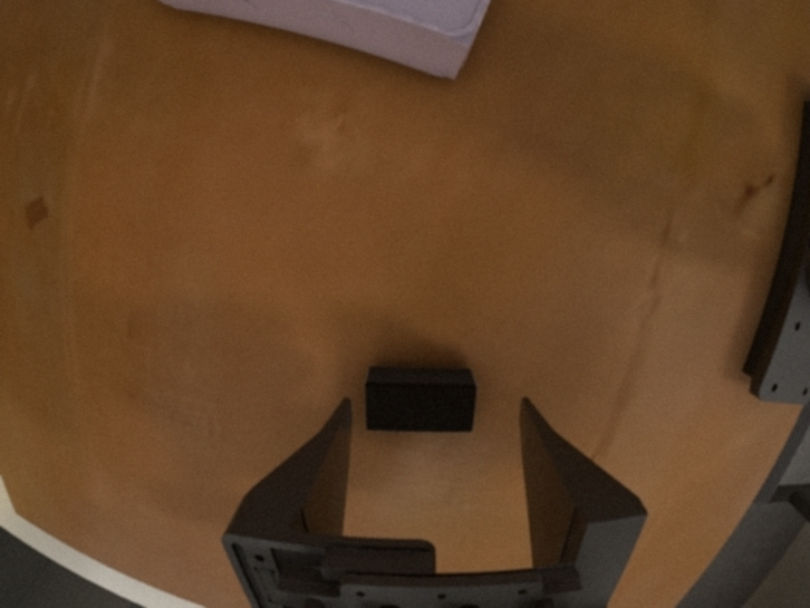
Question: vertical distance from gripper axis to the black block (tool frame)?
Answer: 0.5 cm down

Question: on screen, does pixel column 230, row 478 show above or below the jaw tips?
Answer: below

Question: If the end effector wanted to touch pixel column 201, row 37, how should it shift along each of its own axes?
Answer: 11.3 cm left, 17.2 cm up, 2.7 cm forward

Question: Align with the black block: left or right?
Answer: left

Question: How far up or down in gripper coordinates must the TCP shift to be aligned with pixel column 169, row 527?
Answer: 12.5 cm down

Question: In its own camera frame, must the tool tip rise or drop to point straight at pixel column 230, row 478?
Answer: down

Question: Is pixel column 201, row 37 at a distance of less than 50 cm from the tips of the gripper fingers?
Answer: yes

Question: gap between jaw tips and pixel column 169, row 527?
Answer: 22.5 cm

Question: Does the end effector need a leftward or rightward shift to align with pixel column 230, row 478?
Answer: left

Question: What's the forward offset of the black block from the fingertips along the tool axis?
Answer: 0.7 cm

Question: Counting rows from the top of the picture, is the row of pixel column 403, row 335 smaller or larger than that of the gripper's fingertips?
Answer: smaller

